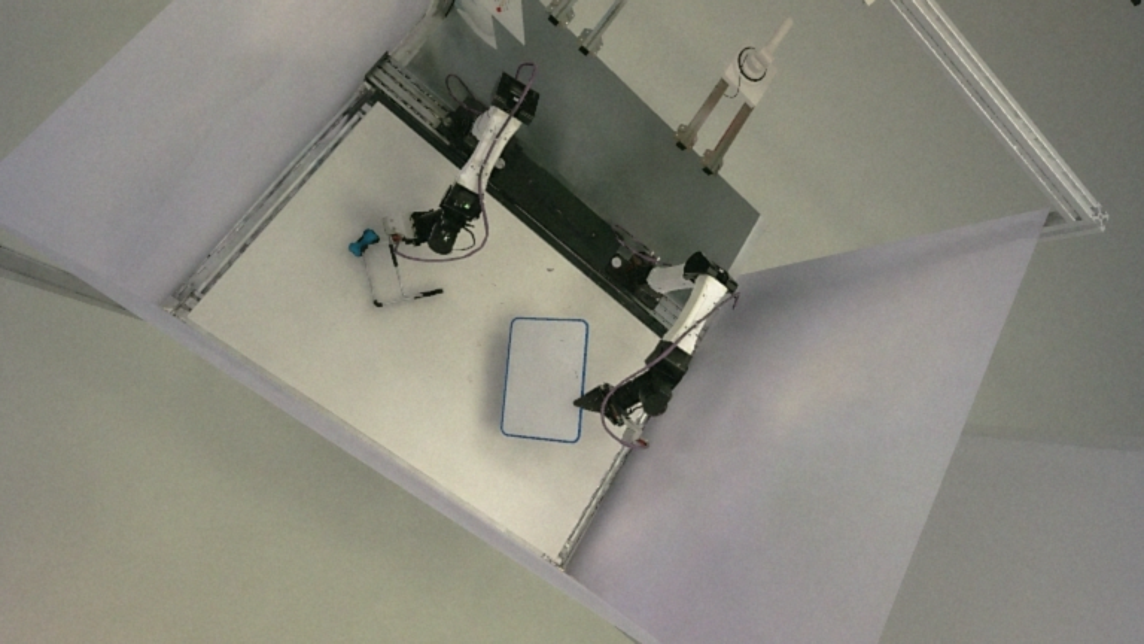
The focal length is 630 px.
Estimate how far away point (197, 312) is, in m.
1.419
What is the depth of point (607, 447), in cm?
181.1
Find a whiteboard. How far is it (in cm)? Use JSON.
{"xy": [531, 413], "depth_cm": 155.2}
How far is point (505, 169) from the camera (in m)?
1.744
